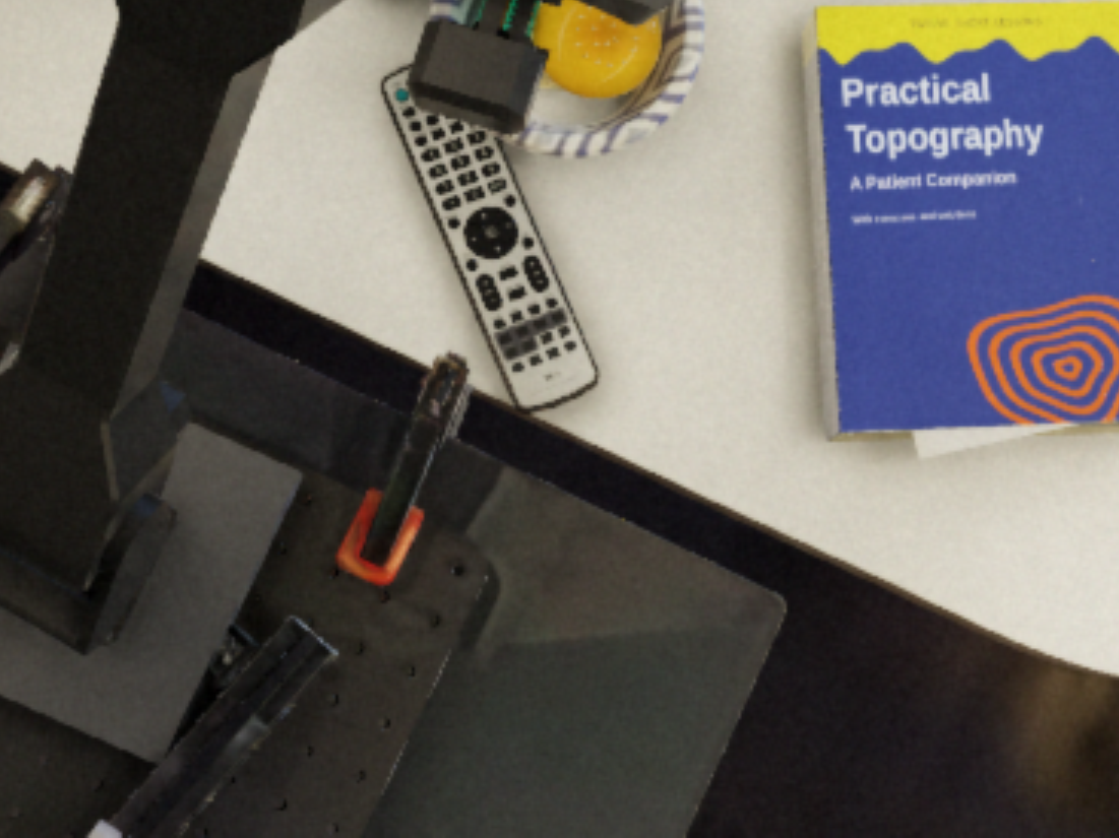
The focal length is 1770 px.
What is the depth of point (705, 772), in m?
0.81
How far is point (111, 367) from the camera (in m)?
0.60
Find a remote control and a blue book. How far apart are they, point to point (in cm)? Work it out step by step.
Remote control: at (504, 257), depth ≈ 97.1 cm
Blue book: at (949, 193), depth ≈ 97.6 cm
Offset across the image ≈ 24.7 cm
Depth offset = 97.6 − 97.1 = 0.5 cm
Total distance = √(offset across the image² + depth offset²) = √(24.7² + 0.5²) = 24.7 cm
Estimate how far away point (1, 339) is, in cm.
80.5
